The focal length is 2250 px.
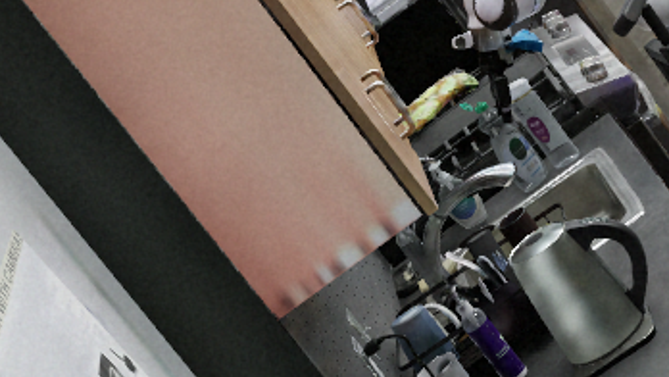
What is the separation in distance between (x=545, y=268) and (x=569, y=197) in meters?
1.082

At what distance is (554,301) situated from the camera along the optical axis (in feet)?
12.628

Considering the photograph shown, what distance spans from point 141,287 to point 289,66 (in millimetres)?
408

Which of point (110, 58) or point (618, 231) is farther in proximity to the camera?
point (618, 231)

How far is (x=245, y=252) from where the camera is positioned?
3439mm

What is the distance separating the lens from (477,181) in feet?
14.991

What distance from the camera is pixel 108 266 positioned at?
3419mm

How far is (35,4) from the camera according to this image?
3327 millimetres

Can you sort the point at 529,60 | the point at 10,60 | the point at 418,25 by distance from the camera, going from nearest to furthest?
the point at 10,60 → the point at 529,60 → the point at 418,25

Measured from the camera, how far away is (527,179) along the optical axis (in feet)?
16.252

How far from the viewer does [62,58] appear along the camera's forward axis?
3.336m

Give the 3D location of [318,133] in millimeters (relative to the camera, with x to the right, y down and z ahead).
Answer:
(-25, -83, 3398)

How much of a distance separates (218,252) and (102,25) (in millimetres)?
387

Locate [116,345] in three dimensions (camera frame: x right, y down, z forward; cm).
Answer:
(-29.9, 21.5, 308.6)

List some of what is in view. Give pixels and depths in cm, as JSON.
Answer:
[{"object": "purple bottle", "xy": [477, 329], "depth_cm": 404.8}, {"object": "cabinet door", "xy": [393, 139], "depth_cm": 353.2}, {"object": "large chrome faucet", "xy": [427, 260], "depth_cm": 464.9}, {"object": "steel electric kettle", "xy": [568, 268], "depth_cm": 383.4}]

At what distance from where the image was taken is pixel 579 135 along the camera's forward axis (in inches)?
200.10

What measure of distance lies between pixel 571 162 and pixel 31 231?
2039mm

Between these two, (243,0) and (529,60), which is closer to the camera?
(243,0)
